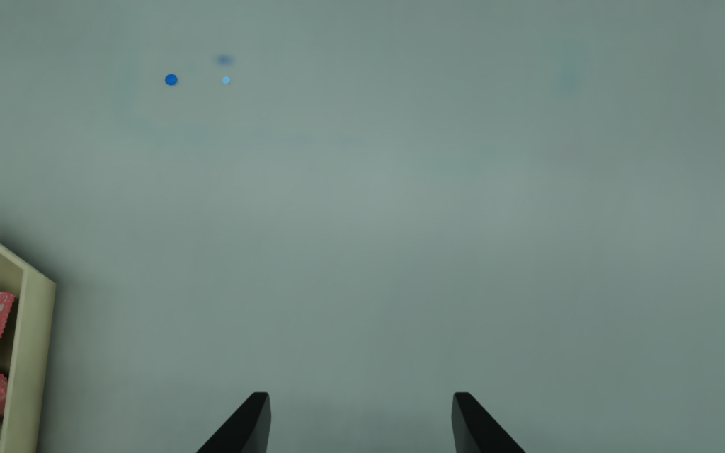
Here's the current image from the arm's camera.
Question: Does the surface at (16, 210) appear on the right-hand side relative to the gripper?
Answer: no

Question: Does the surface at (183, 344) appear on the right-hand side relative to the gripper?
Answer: no

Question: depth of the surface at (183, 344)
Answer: 9.4in

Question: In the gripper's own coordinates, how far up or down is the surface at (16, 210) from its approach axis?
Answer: up 0.1in

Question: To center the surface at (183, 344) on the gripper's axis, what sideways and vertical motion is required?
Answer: left 4.0in and down 2.4in

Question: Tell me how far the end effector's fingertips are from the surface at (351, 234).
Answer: 5.1in

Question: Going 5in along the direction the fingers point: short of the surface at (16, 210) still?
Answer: yes

